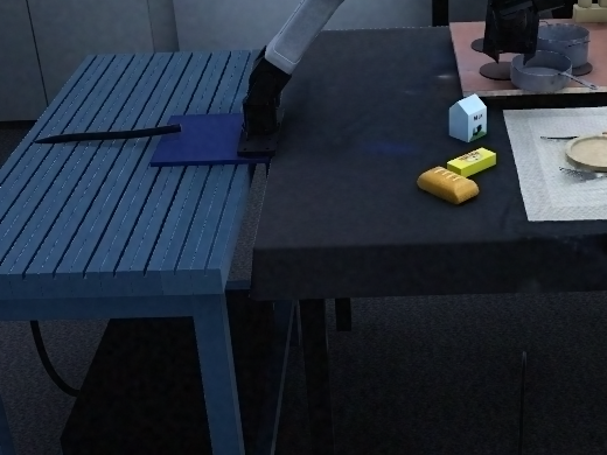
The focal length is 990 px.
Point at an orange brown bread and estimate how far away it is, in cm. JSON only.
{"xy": [441, 180], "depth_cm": 160.3}
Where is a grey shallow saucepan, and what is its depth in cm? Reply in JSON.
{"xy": [536, 71], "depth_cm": 196.0}
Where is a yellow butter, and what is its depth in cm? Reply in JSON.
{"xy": [465, 162], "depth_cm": 167.3}
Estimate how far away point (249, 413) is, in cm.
197.8
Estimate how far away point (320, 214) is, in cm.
157.7
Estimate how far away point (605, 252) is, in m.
1.495
